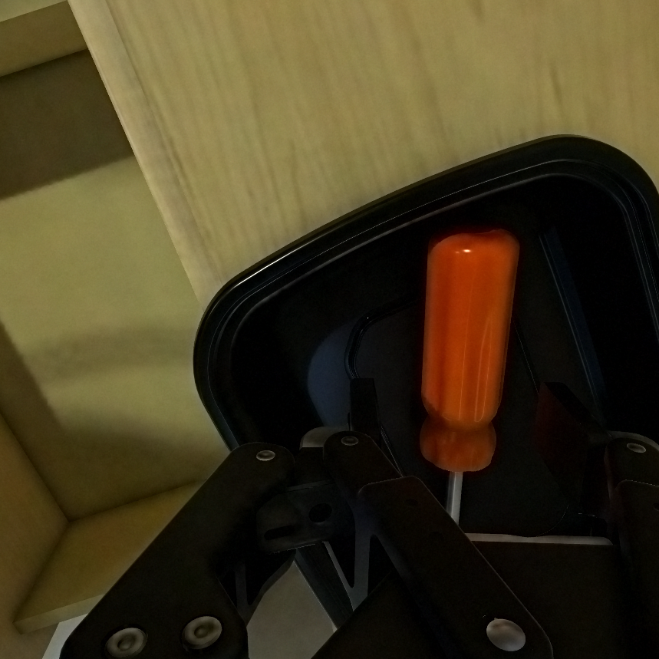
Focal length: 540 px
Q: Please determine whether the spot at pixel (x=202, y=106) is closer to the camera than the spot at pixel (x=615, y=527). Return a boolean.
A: False
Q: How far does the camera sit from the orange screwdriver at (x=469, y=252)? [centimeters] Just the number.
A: 17
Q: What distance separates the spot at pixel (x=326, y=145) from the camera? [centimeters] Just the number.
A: 18
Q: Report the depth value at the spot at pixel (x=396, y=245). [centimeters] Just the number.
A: 20
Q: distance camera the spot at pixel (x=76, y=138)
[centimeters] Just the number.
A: 35
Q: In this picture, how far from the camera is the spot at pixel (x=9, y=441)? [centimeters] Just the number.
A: 41
